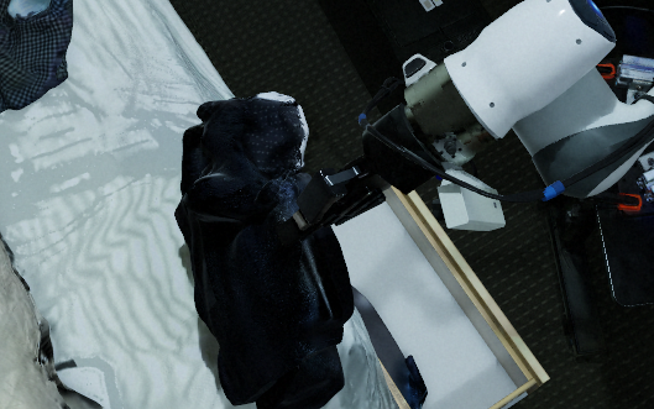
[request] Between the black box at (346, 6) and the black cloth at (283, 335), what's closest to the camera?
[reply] the black cloth
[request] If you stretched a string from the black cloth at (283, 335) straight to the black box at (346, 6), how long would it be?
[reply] ~150.9 centimeters
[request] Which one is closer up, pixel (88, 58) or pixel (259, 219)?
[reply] pixel (259, 219)
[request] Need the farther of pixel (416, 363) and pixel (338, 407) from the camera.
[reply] pixel (416, 363)
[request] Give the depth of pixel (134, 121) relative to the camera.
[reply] ~125.6 centimeters
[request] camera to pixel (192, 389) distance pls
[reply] ~112.0 centimeters
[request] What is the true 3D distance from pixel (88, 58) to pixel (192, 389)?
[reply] ~49.2 centimeters
